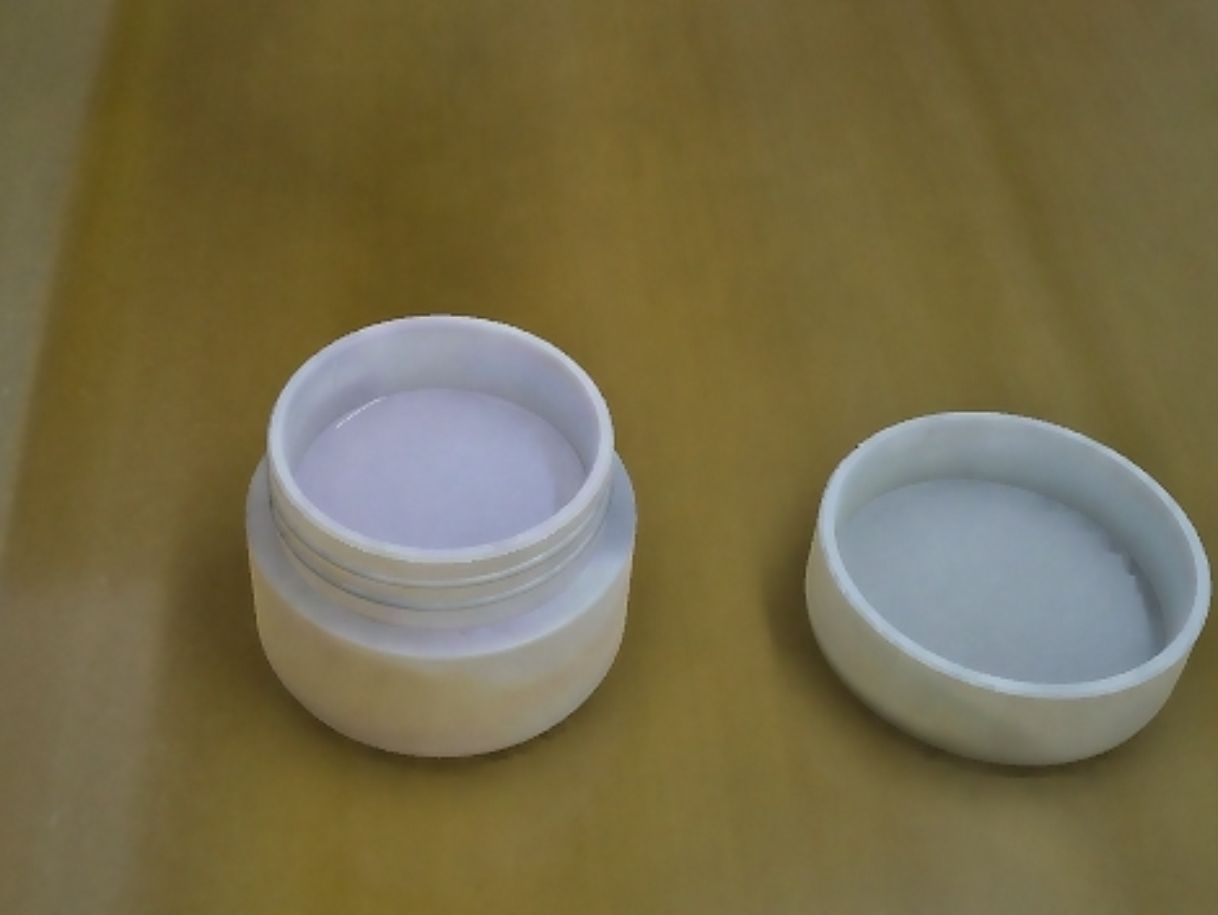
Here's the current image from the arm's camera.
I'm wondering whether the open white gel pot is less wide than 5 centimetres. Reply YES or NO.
YES
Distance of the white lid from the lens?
~15.8 centimetres
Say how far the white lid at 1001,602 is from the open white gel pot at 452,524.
~5.1 centimetres
